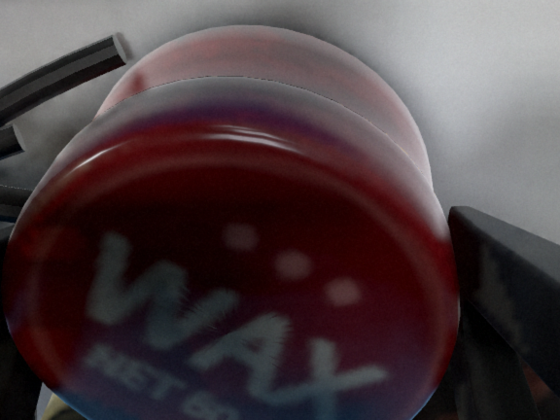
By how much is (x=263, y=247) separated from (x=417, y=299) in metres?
0.018

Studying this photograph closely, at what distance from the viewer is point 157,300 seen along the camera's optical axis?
8.7cm

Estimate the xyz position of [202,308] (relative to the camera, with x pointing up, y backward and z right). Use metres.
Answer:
(-0.011, -0.087, -0.009)

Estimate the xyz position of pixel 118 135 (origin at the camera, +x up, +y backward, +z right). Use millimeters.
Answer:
(8, -77, -16)

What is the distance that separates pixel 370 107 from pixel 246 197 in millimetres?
23

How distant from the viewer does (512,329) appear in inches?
2.84

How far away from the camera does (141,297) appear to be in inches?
3.43

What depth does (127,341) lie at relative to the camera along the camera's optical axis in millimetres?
91

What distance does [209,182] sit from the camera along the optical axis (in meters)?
0.077

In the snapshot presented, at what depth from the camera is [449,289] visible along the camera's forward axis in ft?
0.273

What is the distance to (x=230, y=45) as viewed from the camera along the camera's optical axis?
0.094 meters

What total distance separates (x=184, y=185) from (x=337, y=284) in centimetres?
2.0

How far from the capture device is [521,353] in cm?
7.0
